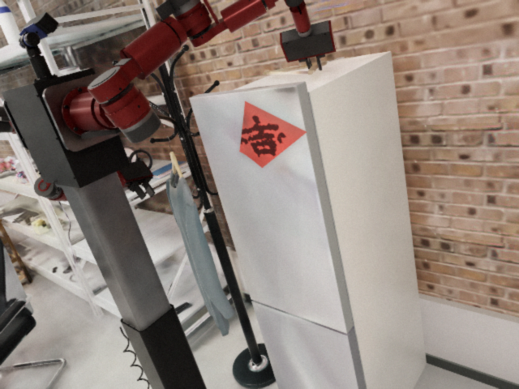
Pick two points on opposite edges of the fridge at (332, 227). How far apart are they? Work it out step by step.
Real size ≈ 71.8 cm
Edge pixels: (232, 239), (410, 218)
Apparent size = √((410 − 232)² + (239 − 218)²) = 179 px
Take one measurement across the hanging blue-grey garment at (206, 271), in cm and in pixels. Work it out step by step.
Real size ≈ 79.0 cm
Edge pixels: (171, 171), (228, 333)
Apparent size = √((228 − 171)² + (333 − 171)²) = 172 px
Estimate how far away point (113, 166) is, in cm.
130.2
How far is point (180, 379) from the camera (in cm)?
165.4
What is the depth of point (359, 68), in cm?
128.0
